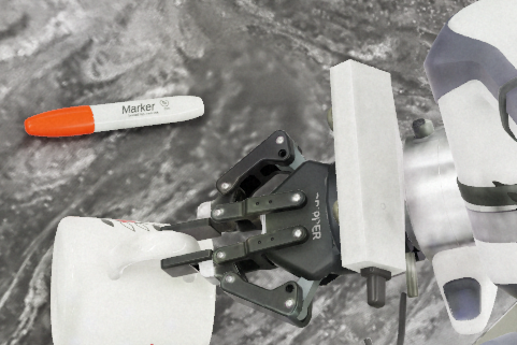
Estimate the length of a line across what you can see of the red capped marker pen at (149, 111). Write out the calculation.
True span ≈ 8.7 cm
Opposite edges: (93, 118), (204, 106)
Span in the image = sqrt((204 - 93)^2 + (118 - 106)^2) = 112 px
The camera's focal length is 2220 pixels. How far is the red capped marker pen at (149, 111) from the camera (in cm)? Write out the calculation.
Depth = focal length * true span / span in the image = 2220 * 8.7 / 112 = 172.4 cm
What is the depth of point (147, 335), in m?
1.52
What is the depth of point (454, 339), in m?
1.65
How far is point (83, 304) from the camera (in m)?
1.50
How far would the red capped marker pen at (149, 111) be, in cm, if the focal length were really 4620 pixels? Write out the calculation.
Depth = focal length * true span / span in the image = 4620 * 8.7 / 112 = 358.9 cm
